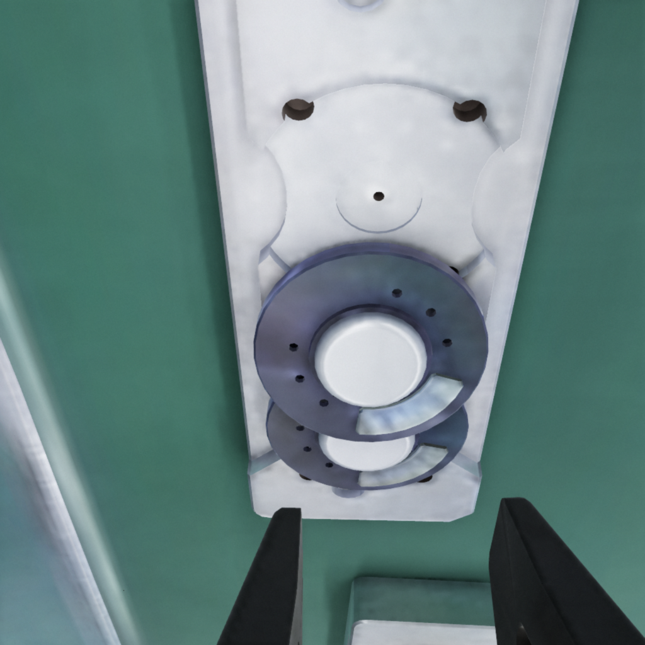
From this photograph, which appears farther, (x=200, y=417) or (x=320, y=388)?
(x=200, y=417)

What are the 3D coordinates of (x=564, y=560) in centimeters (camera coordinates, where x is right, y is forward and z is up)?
(2.6, 8.2, -2.6)

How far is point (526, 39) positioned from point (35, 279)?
0.305ft

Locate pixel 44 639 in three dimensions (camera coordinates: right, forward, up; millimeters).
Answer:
(-86, 236, -98)

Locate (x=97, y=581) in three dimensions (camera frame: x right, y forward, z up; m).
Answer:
(-0.062, 0.213, -0.072)

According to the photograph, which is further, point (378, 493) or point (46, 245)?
point (378, 493)

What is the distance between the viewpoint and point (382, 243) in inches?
4.51

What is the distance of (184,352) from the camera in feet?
0.493

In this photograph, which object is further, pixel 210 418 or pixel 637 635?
pixel 210 418

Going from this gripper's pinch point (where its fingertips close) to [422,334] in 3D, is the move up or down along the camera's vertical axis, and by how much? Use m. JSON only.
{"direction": "up", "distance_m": 0.026}

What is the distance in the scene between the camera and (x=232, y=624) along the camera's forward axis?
76 millimetres

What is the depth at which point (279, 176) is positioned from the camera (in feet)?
0.365

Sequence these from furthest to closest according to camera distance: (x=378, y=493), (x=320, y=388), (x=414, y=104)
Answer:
1. (x=378, y=493)
2. (x=320, y=388)
3. (x=414, y=104)

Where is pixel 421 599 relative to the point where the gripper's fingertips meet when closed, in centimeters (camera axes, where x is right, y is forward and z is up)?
(1.6, 9.9, -4.5)

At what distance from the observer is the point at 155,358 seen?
0.152m

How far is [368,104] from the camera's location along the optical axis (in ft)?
0.333

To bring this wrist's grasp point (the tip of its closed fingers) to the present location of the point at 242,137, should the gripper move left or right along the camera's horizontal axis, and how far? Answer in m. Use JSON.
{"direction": "left", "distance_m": 0.021}

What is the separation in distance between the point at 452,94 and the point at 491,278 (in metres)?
0.032

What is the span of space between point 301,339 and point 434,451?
4.0 centimetres

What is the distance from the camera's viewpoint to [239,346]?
135 mm

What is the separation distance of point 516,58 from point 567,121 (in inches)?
0.94

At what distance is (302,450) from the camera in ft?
0.480

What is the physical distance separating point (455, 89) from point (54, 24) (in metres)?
0.056

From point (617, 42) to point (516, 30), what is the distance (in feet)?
0.075

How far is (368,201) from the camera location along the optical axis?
11.2 cm

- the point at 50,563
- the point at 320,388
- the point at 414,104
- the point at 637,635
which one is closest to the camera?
the point at 637,635

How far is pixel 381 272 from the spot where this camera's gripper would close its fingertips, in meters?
0.037
